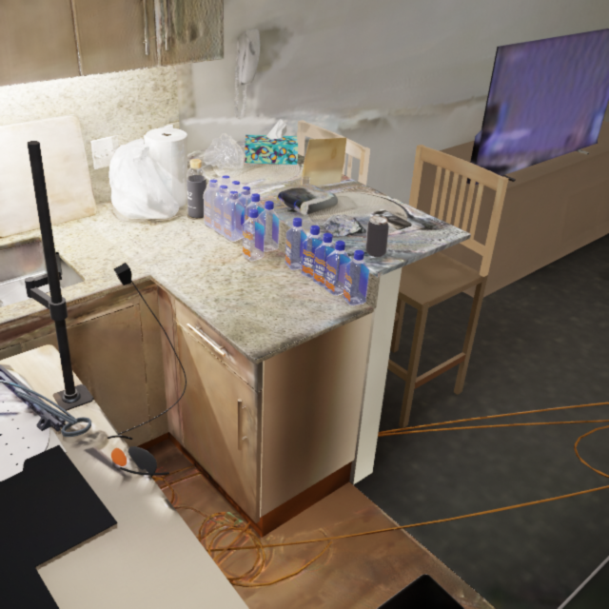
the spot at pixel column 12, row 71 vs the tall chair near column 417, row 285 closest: the spot at pixel column 12, row 71
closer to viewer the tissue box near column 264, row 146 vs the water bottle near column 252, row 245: the water bottle
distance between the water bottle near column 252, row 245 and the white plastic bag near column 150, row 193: 0.5 m
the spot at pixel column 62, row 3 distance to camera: 2.0 m
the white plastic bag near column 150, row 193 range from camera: 2.5 m
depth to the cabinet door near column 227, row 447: 2.3 m
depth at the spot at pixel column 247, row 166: 2.8 m
